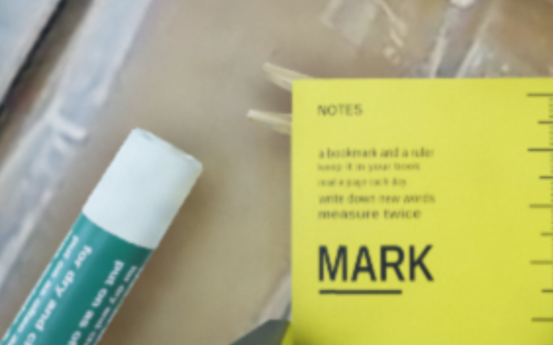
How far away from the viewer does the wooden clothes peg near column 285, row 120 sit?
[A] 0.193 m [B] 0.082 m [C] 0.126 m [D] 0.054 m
C
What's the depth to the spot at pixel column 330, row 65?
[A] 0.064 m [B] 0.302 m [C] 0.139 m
C
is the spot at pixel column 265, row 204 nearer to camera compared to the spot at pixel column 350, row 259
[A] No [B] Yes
A
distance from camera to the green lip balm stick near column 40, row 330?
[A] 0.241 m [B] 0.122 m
B
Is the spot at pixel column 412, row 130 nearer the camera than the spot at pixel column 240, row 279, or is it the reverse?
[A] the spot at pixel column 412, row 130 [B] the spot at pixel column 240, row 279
A
